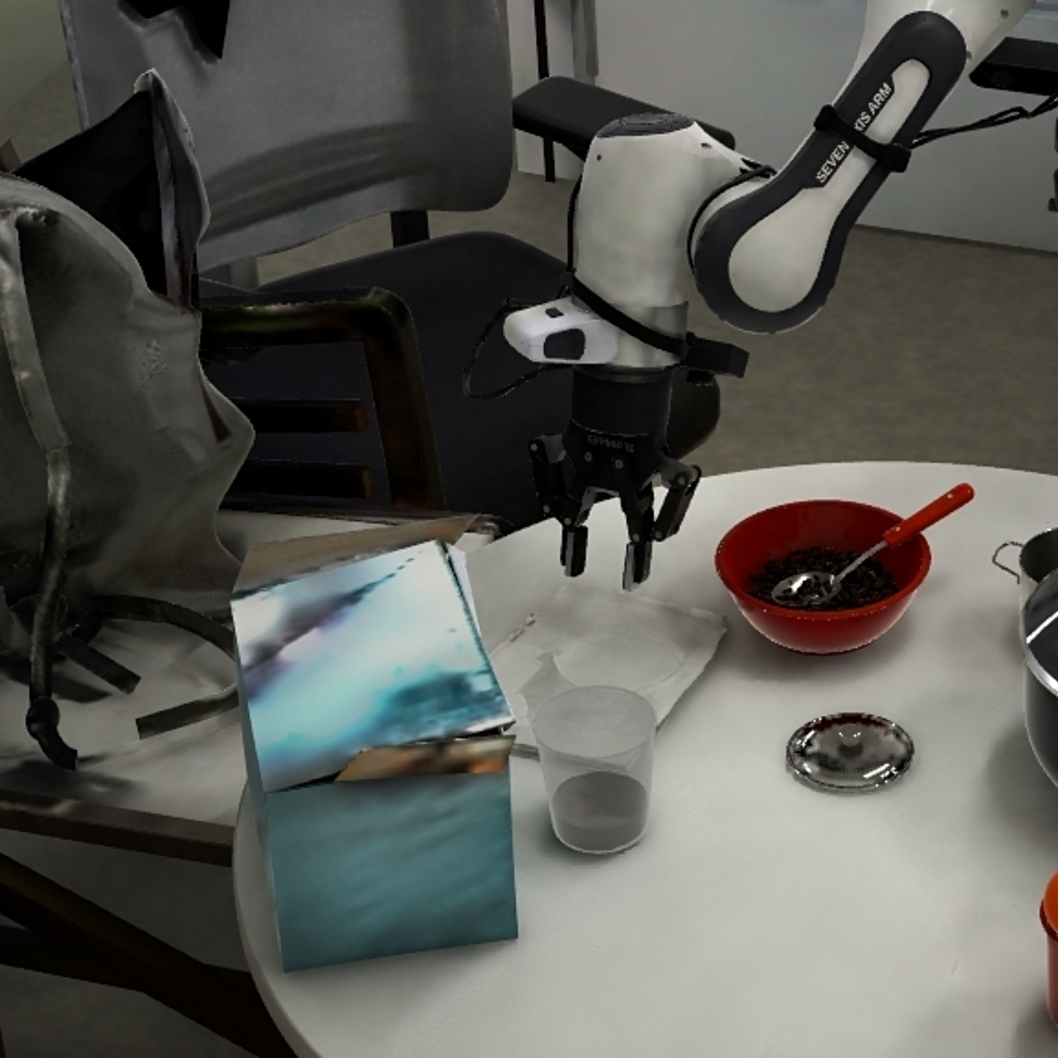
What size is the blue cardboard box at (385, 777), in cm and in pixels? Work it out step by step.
Physical size: about 30.9 cm
Endpoints: (349, 531), (411, 953)
Size in pixels = sqrt((411 - 349)^2 + (953 - 531)^2) = 427 px
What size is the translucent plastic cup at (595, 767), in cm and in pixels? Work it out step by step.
Physical size: about 11.7 cm
Endpoints: (595, 685), (595, 851)
Size in pixels = 851 - 685 = 166 px
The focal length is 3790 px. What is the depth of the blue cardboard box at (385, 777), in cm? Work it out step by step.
Depth = focal length * physical size / size in pixels = 3790 * 30.9 / 427 = 274.3 cm
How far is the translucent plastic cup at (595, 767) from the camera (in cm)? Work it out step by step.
Depth = focal length * physical size / size in pixels = 3790 * 11.7 / 166 = 267.1 cm
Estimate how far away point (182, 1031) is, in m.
3.669
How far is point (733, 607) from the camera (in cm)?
291.1
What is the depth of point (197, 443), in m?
3.144
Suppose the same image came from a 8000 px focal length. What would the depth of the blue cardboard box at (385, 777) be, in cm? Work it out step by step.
Depth = focal length * physical size / size in pixels = 8000 * 30.9 / 427 = 578.9 cm
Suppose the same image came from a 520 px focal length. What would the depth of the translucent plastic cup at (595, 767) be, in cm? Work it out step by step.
Depth = focal length * physical size / size in pixels = 520 * 11.7 / 166 = 36.7 cm
